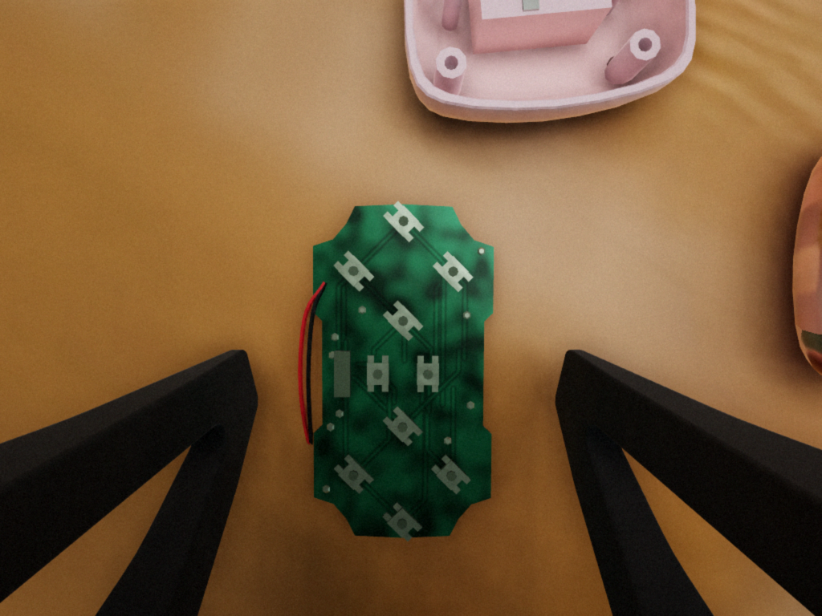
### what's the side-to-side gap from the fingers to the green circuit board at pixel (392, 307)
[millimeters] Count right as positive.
-3

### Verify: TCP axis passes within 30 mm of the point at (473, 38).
Nope

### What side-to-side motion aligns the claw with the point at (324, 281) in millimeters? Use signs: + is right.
-18

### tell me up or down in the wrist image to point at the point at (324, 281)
up

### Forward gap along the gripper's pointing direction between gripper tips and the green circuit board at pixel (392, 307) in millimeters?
12

